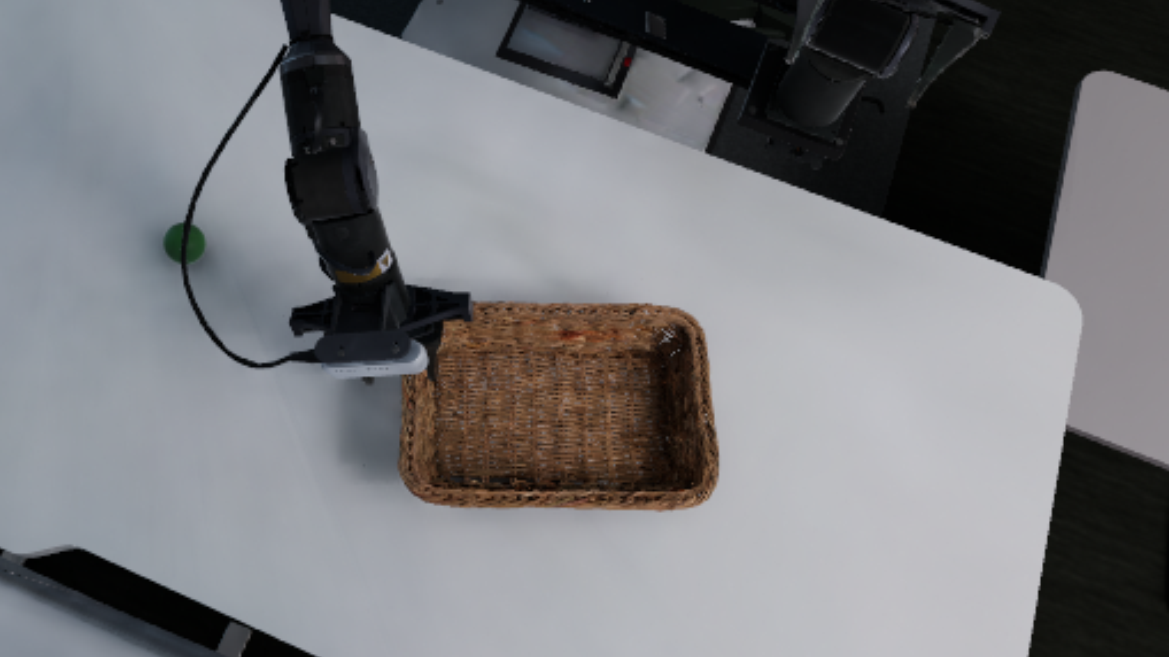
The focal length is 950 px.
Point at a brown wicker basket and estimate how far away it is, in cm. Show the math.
Pixel: (683, 412)
Endpoints: (402, 402), (713, 409)
Size in pixels = √((713 - 402)² + (409 - 402)²) = 311 px
Physical size ≈ 29.9 cm
Depth = focal length · physical size / size in pixels = 950 · 29.9 / 311 = 91.3 cm
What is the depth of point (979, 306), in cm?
103.6
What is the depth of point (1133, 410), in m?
1.28
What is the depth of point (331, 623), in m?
0.88
